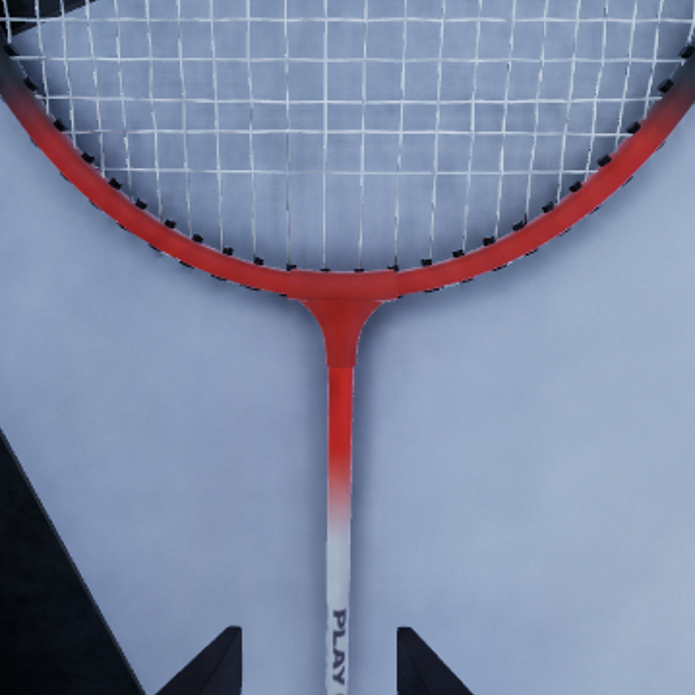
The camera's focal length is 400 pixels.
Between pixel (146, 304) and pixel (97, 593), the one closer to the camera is pixel (146, 304).
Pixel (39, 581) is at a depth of 5.4 inches.
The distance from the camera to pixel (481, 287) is 4.5 inches.
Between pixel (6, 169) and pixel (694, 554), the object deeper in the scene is pixel (694, 554).
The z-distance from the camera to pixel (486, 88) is 3.9 inches.
